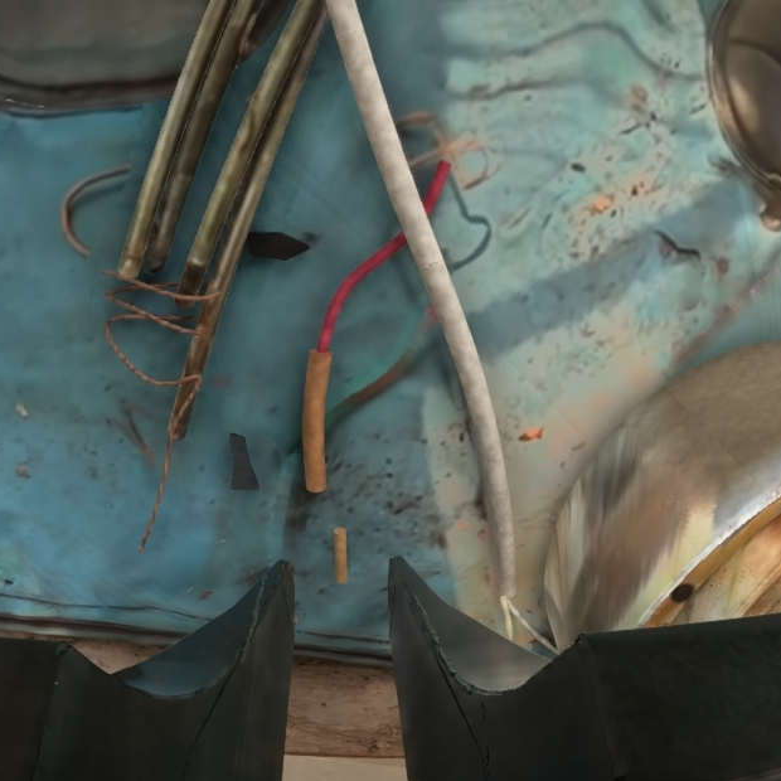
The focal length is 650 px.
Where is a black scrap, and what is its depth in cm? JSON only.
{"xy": [282, 247], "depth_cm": 11.9}
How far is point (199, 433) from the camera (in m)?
0.14
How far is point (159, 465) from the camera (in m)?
0.15
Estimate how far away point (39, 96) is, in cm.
10.4
